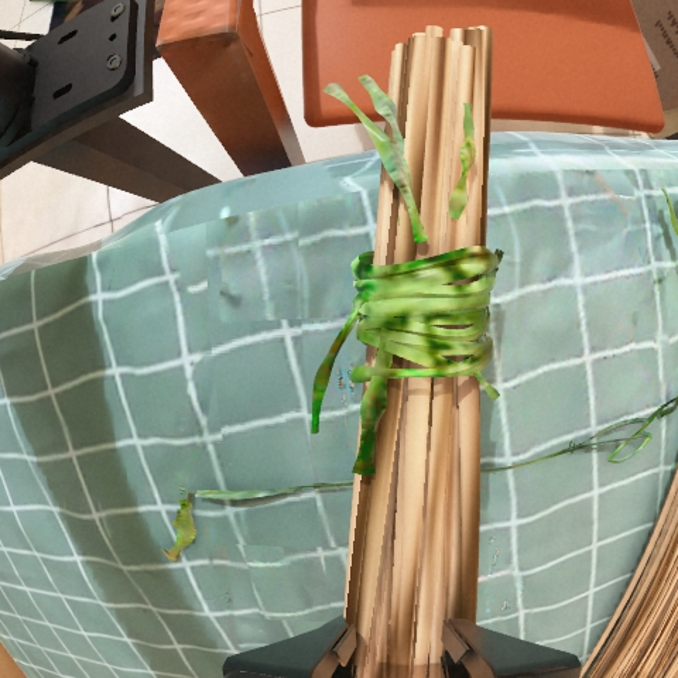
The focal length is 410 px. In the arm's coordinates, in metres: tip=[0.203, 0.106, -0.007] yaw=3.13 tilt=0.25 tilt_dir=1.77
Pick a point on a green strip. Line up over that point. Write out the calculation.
Green strip: at (182, 531)
Where the gripper would land: (392, 539)
Error right in the image ≈ -0.115 m
Error up in the image ≈ 0.000 m
Image right, in the arm's axes = (cos(yaw), sin(yaw)) = (cos(3.13), sin(3.13)) = (-1.000, 0.012)
Image up, in the arm's axes = (-sin(yaw), cos(yaw)) = (-0.012, -1.000)
Move = error right × image right + error up × image up = -0.115 × (-1.000, 0.012) + 0.000 × (-0.012, -1.000) = (0.115, -0.001) m
Goal = tip + move = (0.203, 0.106) + (0.115, -0.001) = (0.318, 0.105) m
Distance to move = √(0.115² + (-0.001)²) = 0.115 m
Lined up before moving (within 0.02 m)? 0.115 ≥ 0.02, so no
